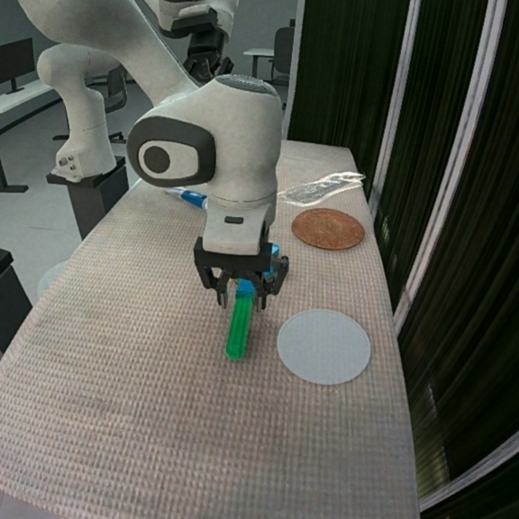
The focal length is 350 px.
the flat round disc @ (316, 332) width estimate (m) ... 0.145
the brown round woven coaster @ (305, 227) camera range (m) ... 0.765
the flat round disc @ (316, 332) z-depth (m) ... 0.544
